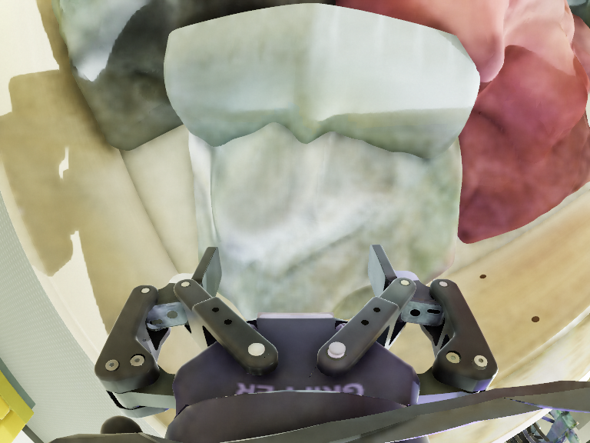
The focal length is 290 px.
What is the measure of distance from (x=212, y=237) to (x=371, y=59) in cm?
15.1

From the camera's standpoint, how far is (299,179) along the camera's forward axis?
153 millimetres

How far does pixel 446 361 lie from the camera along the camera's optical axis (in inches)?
3.11

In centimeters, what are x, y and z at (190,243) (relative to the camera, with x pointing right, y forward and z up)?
(-9.7, 25.6, -2.0)

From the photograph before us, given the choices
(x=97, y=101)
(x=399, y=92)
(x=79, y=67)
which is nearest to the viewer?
(x=399, y=92)

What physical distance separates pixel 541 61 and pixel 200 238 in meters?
0.294

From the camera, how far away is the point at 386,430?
0.029 m

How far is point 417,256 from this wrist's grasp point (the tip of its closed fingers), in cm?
10.4

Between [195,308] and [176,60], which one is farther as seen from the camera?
[176,60]

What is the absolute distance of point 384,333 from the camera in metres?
0.107

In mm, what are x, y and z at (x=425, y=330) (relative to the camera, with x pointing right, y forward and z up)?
(63, 122, -52)

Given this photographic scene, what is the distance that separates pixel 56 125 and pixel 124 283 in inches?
5.09

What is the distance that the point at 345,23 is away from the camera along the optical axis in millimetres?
121

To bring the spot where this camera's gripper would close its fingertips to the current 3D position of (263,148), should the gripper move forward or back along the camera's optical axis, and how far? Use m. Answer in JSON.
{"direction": "back", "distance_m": 0.034}

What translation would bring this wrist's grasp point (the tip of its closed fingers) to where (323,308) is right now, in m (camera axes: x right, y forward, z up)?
(0.020, 0.017, -0.044)

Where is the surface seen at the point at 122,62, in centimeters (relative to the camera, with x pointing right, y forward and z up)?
(-13.4, 17.2, 12.3)

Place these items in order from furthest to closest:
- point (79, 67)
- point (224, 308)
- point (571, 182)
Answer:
point (571, 182) > point (79, 67) > point (224, 308)

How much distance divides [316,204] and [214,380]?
0.339 ft

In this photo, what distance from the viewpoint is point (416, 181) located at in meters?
0.169

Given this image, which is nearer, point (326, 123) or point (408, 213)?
point (326, 123)

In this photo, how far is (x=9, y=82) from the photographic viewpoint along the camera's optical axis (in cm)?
10.6

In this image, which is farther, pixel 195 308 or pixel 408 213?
pixel 408 213

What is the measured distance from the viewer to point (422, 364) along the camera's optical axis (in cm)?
18.5

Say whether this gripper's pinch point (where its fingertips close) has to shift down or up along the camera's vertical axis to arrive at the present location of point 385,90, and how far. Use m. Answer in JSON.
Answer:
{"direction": "up", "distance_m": 0.084}

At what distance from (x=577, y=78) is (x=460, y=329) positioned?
207mm

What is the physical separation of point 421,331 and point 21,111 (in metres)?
0.347

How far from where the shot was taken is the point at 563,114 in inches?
5.32
